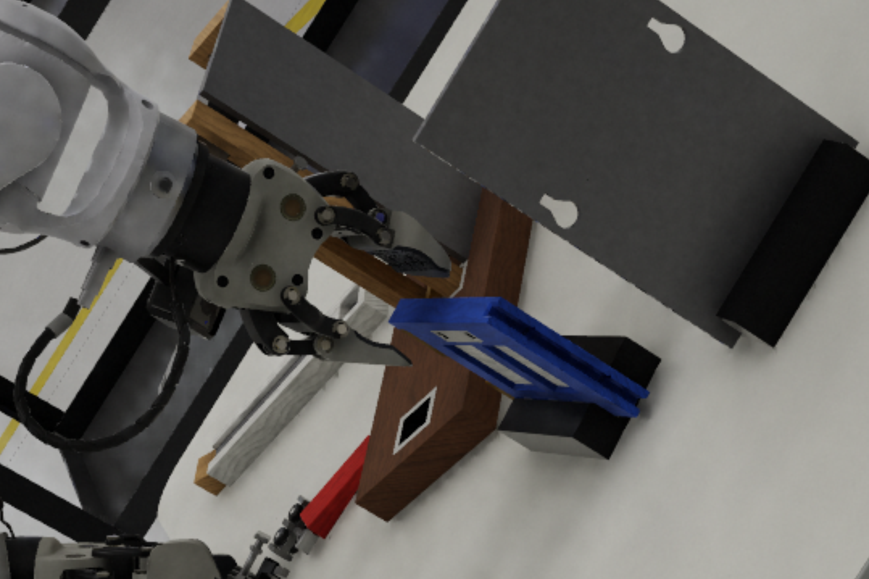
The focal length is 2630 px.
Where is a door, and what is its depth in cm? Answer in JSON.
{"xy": [497, 342], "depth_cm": 133.7}
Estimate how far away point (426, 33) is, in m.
2.896
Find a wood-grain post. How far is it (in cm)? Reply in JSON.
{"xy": [274, 391], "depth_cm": 183.6}
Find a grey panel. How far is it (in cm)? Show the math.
Position in the image: (536, 100)
Edge pixels: (478, 30), (772, 222)
Apparent span = sqrt((772 - 478)^2 + (222 - 30)^2) = 351 px
Actual span ≈ 17.5 cm
Distance from the camera = focal length * actual span / apparent span = 2630 * 17.5 / 351 = 131.1 cm
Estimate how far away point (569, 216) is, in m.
1.582
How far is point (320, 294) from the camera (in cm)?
193.5
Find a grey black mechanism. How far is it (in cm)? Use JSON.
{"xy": [282, 544], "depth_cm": 168.7}
